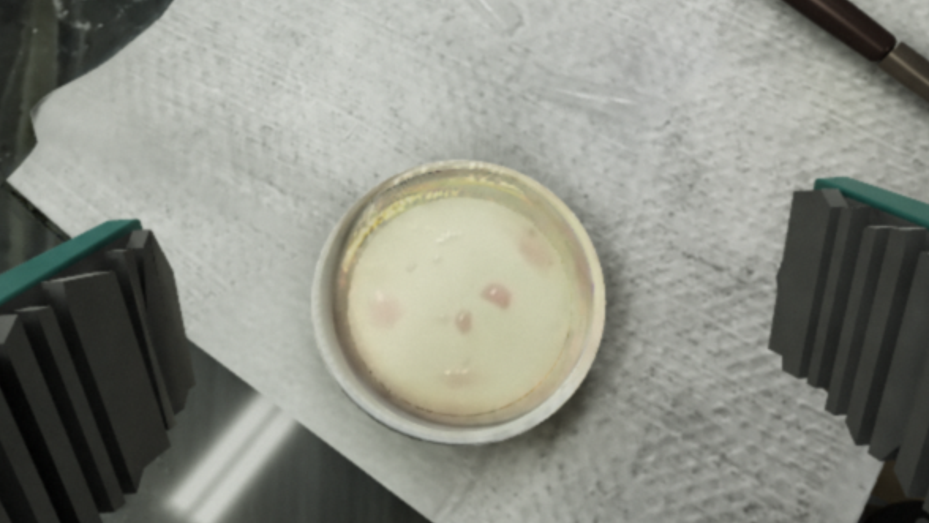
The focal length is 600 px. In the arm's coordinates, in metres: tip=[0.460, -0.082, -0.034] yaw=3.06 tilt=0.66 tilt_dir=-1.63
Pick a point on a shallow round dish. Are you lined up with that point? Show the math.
Shallow round dish: pixel (466, 356)
Spot straight below the gripper: (486, 349)
Offset right in the image ≈ -0.005 m
Offset up in the image ≈ -0.001 m
Image right, in the arm's axes = (cos(yaw), sin(yaw)) = (cos(3.06), sin(3.06)) = (-0.997, 0.082)
Image up, in the arm's axes = (-sin(yaw), cos(yaw)) = (-0.082, -0.997)
Move = offset right · image right + offset up · image up = -0.005 · (-0.997, 0.082) + (-0.001) · (-0.082, -0.997) = (0.005, 0.001) m
Goal = tip + move = (0.460, -0.082) + (0.005, 0.001) = (0.465, -0.081) m
Length of the move = √(0.005² + 0.001²) = 0.005 m
Lined up (within 0.02 m)? 0.005 < 0.02, so yes
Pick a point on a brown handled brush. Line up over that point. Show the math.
Brown handled brush: pixel (827, 8)
Spot straight below the gripper: (486, 349)
Offset right in the image ≈ 0.092 m
Offset up in the image ≈ 0.081 m
Image right, in the arm's axes = (cos(yaw), sin(yaw)) = (cos(3.06), sin(3.06)) = (-0.997, 0.082)
Image up, in the arm's axes = (-sin(yaw), cos(yaw)) = (-0.082, -0.997)
Move = offset right · image right + offset up · image up = 0.092 · (-0.997, 0.082) + 0.081 · (-0.082, -0.997) = (-0.098, -0.073) m
Goal = tip + move = (0.460, -0.082) + (-0.098, -0.073) = (0.362, -0.155) m
Length of the move = √((-0.098)² + (-0.073)²) = 0.122 m
Lined up already (within 0.02 m)? 0.122 ≥ 0.02, so no
